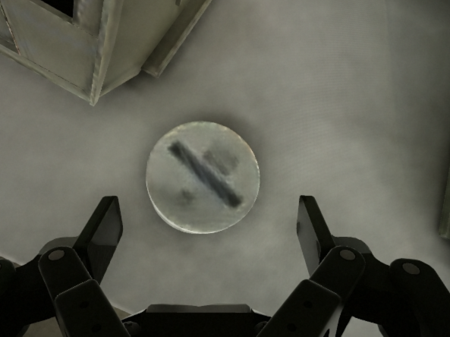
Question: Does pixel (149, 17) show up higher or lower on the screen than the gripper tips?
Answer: higher

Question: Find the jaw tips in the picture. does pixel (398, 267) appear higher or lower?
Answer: lower

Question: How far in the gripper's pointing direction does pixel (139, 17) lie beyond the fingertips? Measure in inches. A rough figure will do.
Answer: 2

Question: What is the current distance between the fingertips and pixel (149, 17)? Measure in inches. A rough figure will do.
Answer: 4

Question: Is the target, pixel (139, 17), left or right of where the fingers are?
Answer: left

